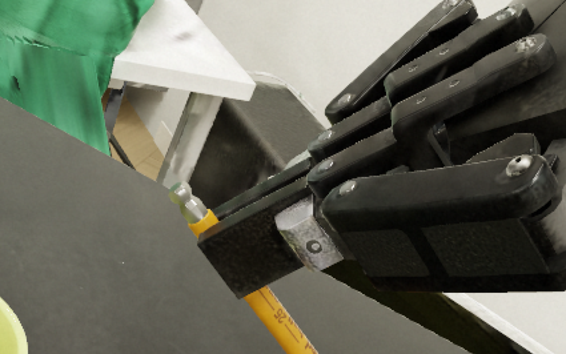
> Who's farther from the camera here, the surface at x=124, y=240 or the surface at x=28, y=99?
the surface at x=28, y=99
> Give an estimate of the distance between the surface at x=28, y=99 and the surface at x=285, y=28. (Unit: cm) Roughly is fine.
around 125 centimeters
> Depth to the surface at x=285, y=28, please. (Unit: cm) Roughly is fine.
around 202 centimeters
